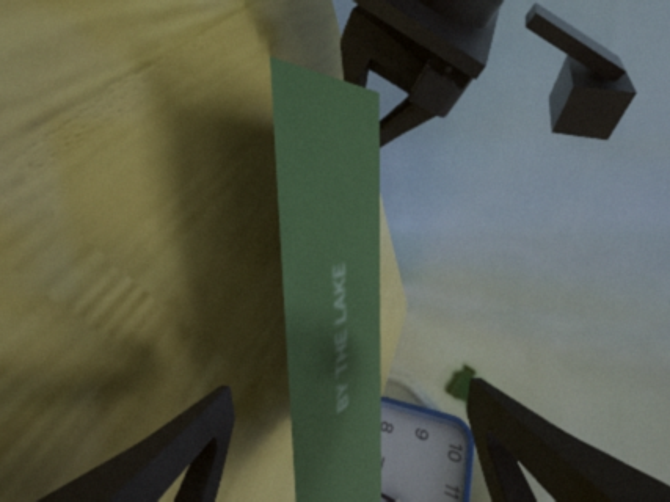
<question>What's the distance between pixel [393, 267] and the green photo album near [328, 424]?</question>
<answer>approx. 28.5 centimeters</answer>
<question>Using depth, how far is pixel [347, 242] from pixel [143, 389]?</question>
<answer>approx. 9.3 centimeters</answer>
<question>What is the distance between the camera and pixel [320, 29]?</question>
<answer>approx. 22.1 centimeters</answer>
<question>Is pixel [174, 421] more in the foreground than the green photo album near [328, 424]? (yes/no)</question>
<answer>yes</answer>
<question>What's the z-distance of pixel [143, 389] from the camera?</question>
<answer>approx. 12.4 centimeters</answer>
<question>Estimate the distance from the camera to pixel [347, 242].</question>
<answer>approx. 11.8 centimeters</answer>
<question>Pixel [174, 421] to pixel [185, 168], how far?</question>
<answer>approx. 9.4 centimeters</answer>
